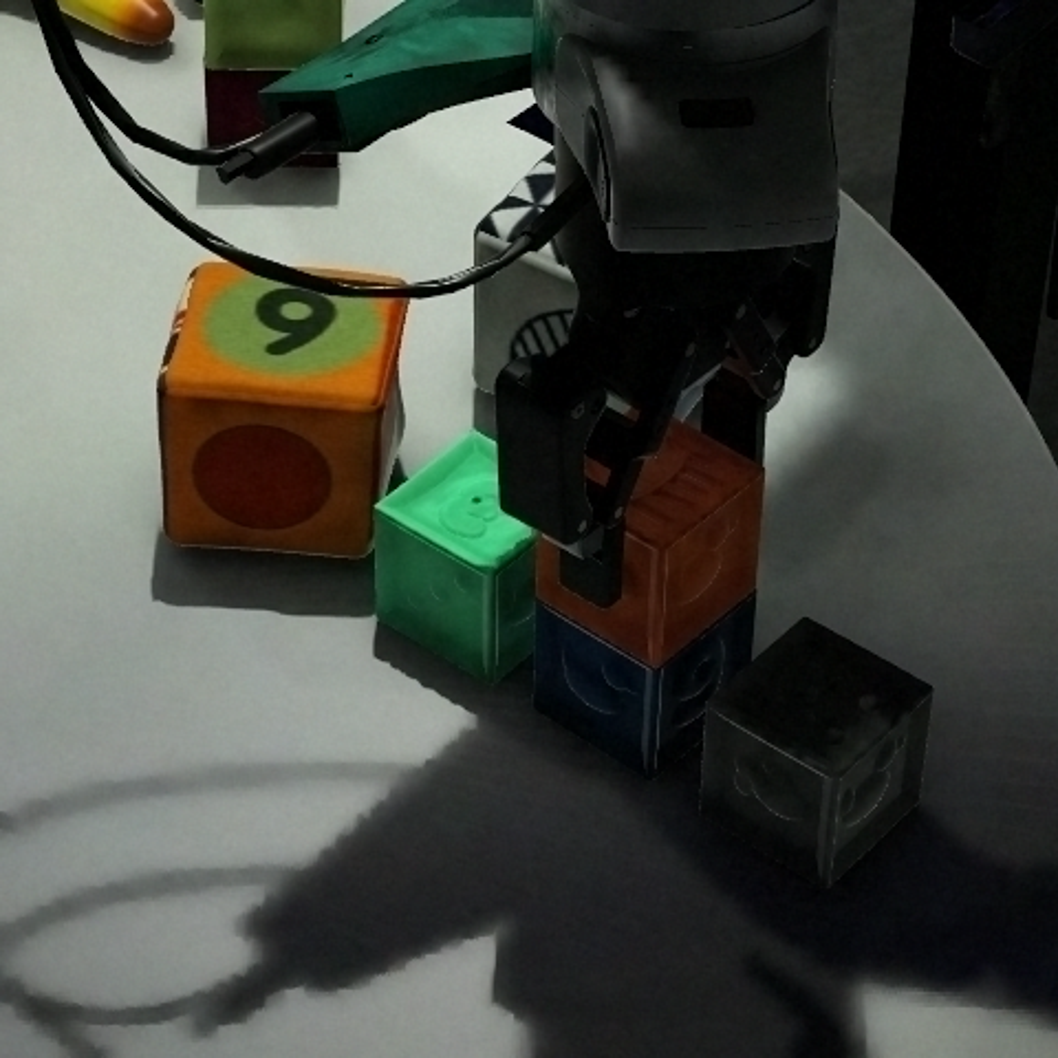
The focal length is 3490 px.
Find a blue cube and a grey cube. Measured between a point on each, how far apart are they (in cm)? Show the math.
Blue cube: at (666, 713), depth ≈ 117.4 cm
Grey cube: at (840, 721), depth ≈ 113.7 cm
Difference in the image plane ≈ 5.7 cm
Depth difference = 117.4 - 113.7 = 3.7 cm
Distance = sqrt(difference in the image plane^2 + depth difference^2) = sqrt(5.7^2 + 3.7^2) = 6.8 cm
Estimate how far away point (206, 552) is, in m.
1.258
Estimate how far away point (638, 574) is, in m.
1.131
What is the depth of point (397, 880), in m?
1.143
